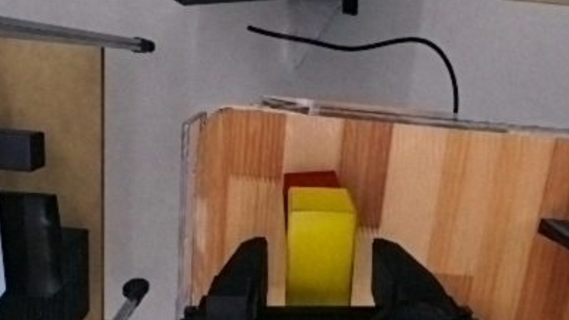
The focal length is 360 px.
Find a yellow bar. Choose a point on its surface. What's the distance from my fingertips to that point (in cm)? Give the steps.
Where the fingertips would meet: at (318, 261), depth: about 16.5 cm
Yellow bar: at (330, 220), depth: about 14.8 cm
Ahead = object depth - fingertip depth = 14.8 - 16.5 = -1.7 cm
Right of the fingertips: about 0.3 cm
Down from the fingertips: about -2.3 cm
Straight-line distance = sqrt(ahead^2 + right^2 + down^2) = sqrt((-1.7)^2 + 0.3^2 + (-2.3)^2) = 2.9 cm
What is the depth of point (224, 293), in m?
0.116
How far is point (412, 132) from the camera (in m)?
0.202
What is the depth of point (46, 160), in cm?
58.5
